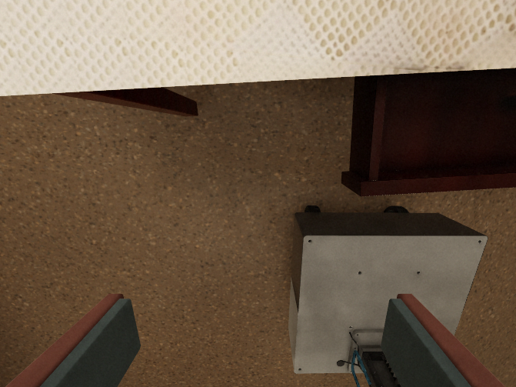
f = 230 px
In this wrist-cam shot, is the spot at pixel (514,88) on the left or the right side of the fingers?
right

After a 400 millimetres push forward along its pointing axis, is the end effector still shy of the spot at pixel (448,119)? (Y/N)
N

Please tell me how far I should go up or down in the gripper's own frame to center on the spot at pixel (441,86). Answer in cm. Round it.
up 11

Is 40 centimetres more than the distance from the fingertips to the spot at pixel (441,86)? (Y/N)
Y

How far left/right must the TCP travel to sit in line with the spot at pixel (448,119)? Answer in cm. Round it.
right 20

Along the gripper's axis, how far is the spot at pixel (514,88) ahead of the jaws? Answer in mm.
201

